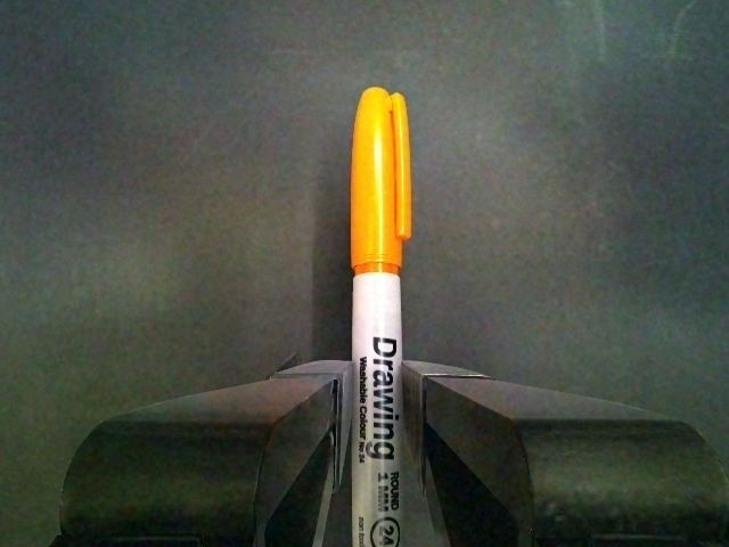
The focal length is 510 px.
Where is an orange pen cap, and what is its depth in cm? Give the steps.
Location: (382, 223)
Endpoints: (350, 178), (409, 178)
Span in pixels = 409 − 350 = 59 px
True span ≈ 1.5 cm
Distance = focal length × true span / span in pixels = 510 × 1.5 / 59 = 13.0 cm
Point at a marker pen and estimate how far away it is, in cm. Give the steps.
Location: (371, 478)
Endpoints: (352, 405), (402, 405)
Span in pixels = 402 − 352 = 50 px
True span ≈ 1.2 cm
Distance = focal length × true span / span in pixels = 510 × 1.2 / 50 = 12.2 cm
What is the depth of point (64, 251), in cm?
17.2
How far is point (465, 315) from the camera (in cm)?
16.7
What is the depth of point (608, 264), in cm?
17.1
